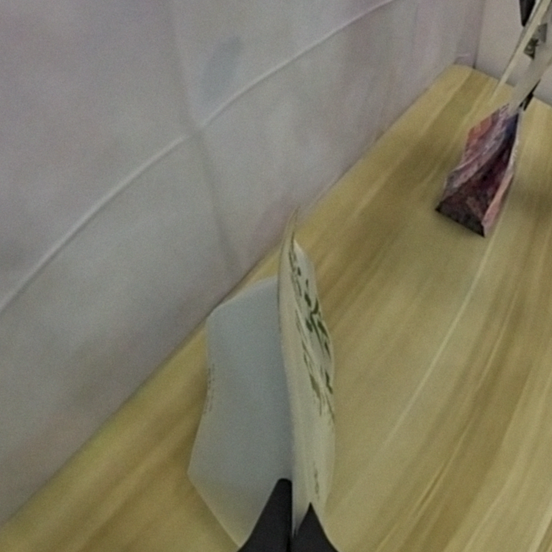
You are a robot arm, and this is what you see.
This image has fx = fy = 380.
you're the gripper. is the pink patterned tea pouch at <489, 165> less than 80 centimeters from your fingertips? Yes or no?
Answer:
Yes
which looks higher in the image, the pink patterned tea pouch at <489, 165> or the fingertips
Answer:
The pink patterned tea pouch at <489, 165>
